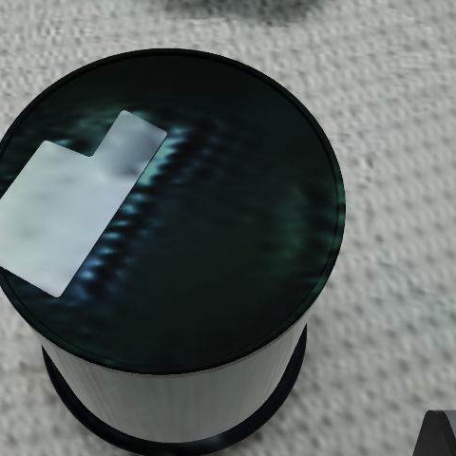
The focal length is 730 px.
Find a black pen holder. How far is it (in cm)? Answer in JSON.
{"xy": [180, 335], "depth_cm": 14.9}
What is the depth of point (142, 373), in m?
0.145
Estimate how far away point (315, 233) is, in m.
0.158
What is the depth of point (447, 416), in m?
0.114
